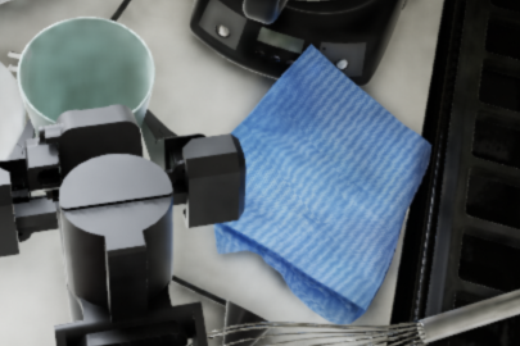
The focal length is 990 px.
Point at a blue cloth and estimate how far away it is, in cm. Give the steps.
Pixel: (328, 196)
Endpoints: (234, 129), (400, 232)
Span in the image = √((400 - 234)² + (232 - 129)²) = 195 px
Physical span ≈ 14.7 cm
Distance = focal length × physical span / span in the image = 990 × 14.7 / 195 = 74.6 cm
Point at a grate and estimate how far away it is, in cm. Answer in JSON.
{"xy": [471, 54], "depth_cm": 79.1}
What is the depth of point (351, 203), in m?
0.74
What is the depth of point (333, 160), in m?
0.76
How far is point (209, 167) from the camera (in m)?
0.62
